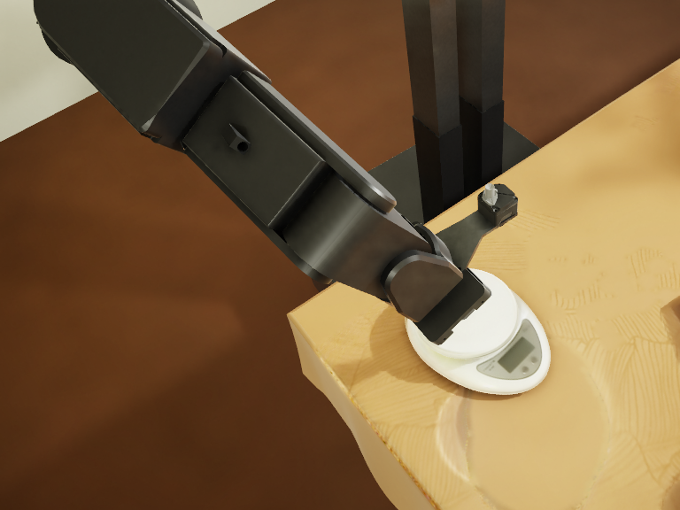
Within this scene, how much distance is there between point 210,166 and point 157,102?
0.057 metres

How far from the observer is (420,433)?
2.093 feet

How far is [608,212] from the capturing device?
0.764 metres

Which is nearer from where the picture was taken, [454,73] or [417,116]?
[454,73]

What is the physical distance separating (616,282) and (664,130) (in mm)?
258

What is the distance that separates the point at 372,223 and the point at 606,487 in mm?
352

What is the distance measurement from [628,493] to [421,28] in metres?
0.697

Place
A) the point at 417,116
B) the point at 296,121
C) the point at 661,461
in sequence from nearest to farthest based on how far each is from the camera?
the point at 296,121, the point at 661,461, the point at 417,116

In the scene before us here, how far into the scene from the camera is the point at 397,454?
2.064 ft

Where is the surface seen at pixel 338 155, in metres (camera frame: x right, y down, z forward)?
(-0.001, -0.068, 0.435)

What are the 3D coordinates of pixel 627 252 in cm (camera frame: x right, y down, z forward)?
(32.7, -0.3, 72.5)

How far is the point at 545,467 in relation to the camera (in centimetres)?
59.7

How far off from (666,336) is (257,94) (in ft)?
1.592

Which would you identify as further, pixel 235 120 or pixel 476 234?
pixel 476 234

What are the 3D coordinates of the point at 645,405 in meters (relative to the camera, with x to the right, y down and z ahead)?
(0.296, 0.145, 0.616)

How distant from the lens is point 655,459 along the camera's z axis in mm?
584

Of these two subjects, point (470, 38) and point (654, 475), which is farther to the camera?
point (470, 38)

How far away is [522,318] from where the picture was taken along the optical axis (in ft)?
2.214

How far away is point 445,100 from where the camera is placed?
1.058 metres

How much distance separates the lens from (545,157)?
32.93 inches

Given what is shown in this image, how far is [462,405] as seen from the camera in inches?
25.53

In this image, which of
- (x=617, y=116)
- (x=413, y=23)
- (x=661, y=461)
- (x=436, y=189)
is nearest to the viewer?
(x=661, y=461)

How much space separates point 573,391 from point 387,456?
200mm
